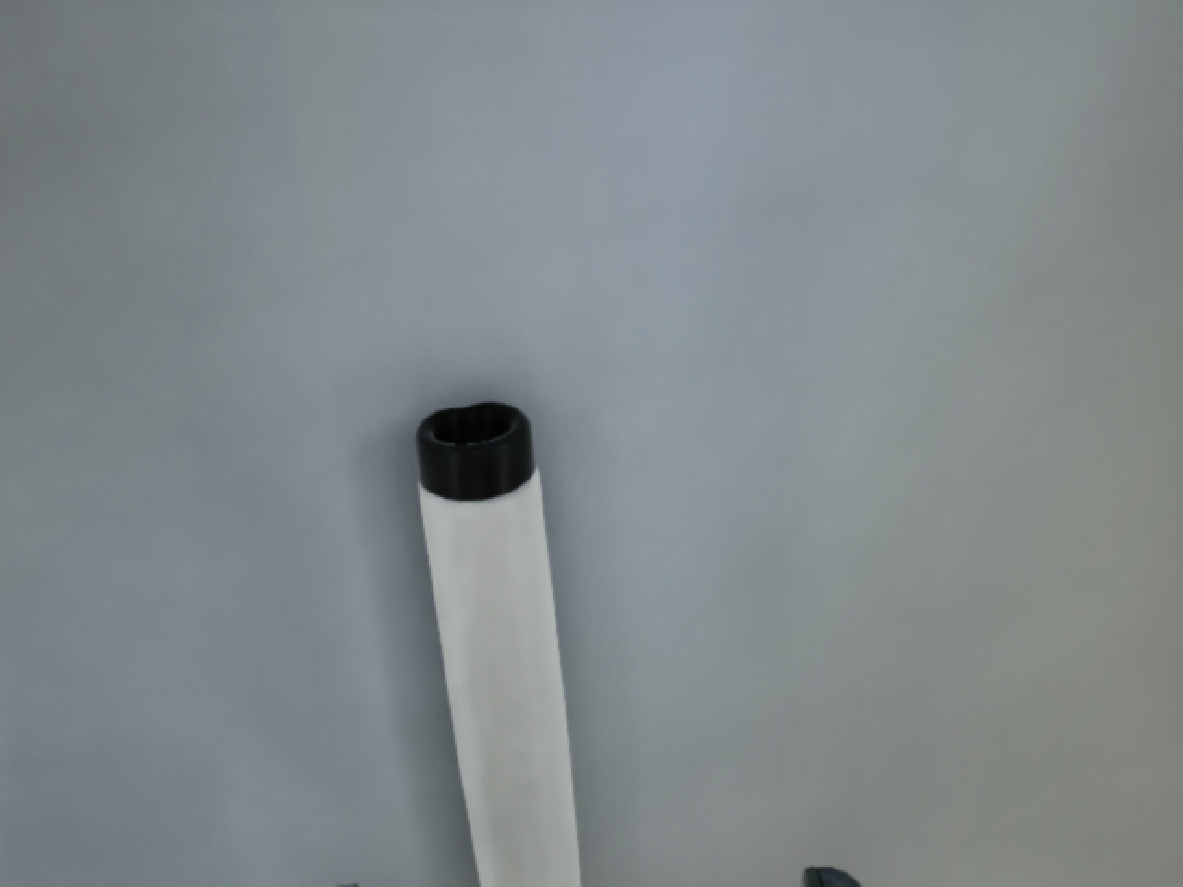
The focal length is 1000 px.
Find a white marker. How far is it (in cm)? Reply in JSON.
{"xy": [505, 680], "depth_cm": 9.2}
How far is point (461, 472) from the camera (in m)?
0.08
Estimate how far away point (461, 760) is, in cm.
10.0
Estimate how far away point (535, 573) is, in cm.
8.9
